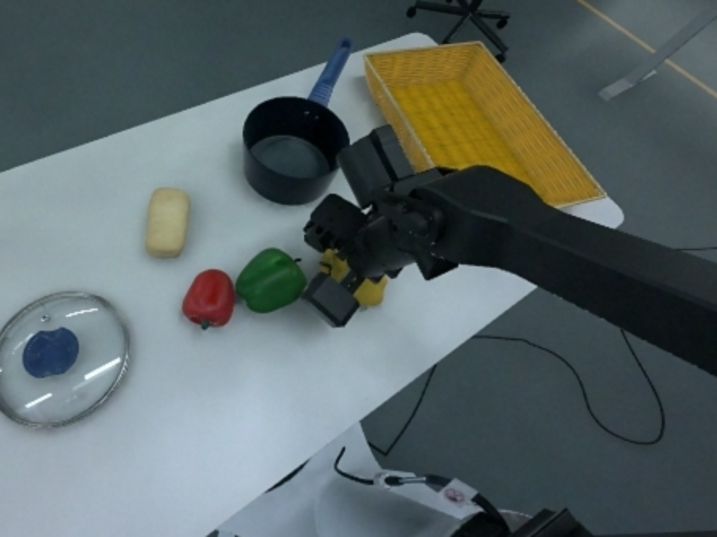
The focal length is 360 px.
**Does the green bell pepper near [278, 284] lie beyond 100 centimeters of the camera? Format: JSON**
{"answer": false}

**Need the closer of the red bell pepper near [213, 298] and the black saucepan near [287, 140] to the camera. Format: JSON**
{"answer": "red bell pepper"}

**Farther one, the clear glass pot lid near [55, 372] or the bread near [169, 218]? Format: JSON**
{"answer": "bread"}

